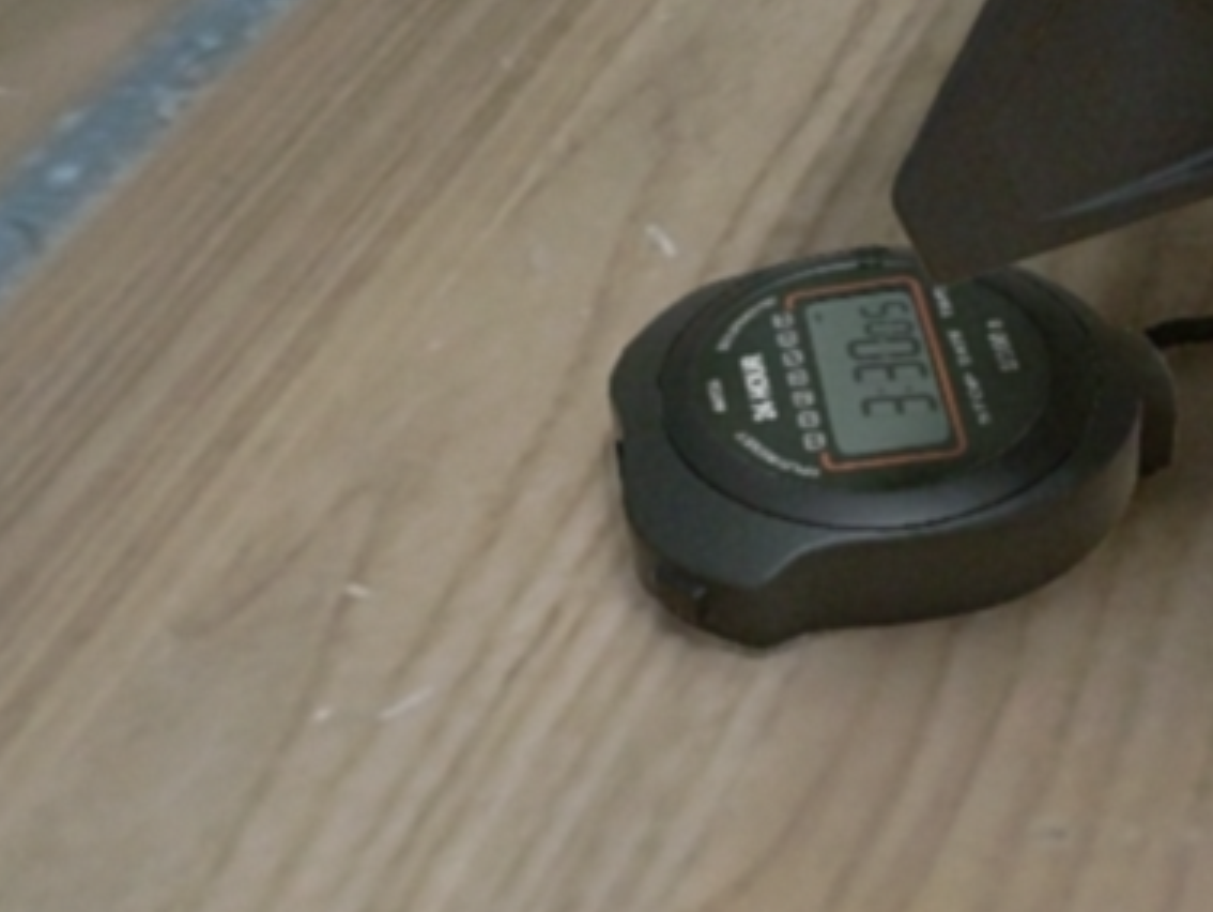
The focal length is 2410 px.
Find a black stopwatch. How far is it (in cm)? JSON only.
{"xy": [1012, 428], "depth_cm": 29.3}
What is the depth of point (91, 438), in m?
0.342
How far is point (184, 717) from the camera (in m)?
0.298
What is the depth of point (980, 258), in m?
0.230
